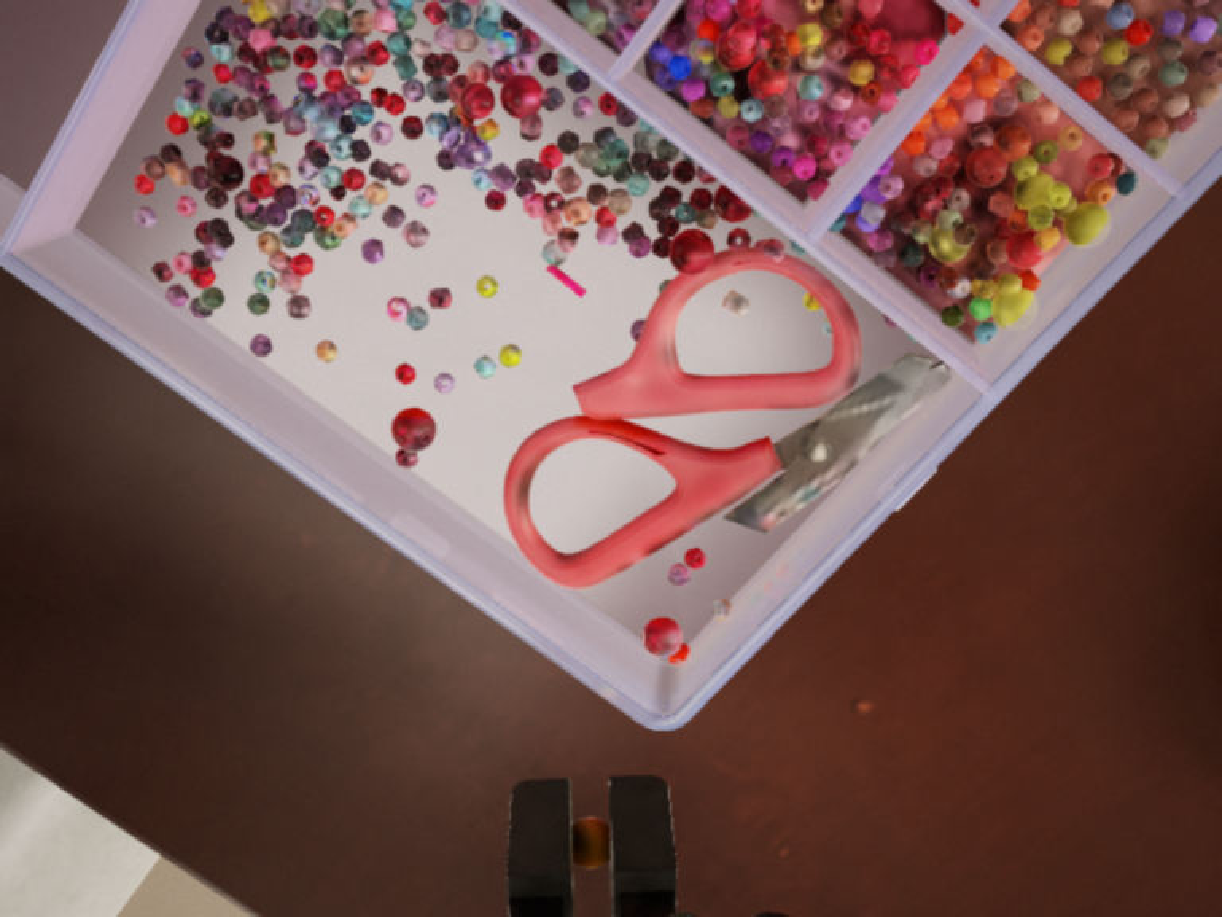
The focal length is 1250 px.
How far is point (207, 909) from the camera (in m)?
1.26
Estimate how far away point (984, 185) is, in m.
0.16
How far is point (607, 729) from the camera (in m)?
0.20
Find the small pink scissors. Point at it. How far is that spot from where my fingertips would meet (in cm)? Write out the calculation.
Where the fingertips would meet: at (590, 825), depth ≈ 17.0 cm
Small pink scissors: at (686, 507), depth ≈ 17.9 cm
Ahead = object depth − fingertip depth = 17.9 − 17.0 = 0.9 cm
Right of the fingertips ≈ 1.4 cm
Down from the fingertips ≈ -4.3 cm
Distance = √(ahead² + right² + down²) = √(0.9² + 1.4² + (-4.3)²) = 4.6 cm
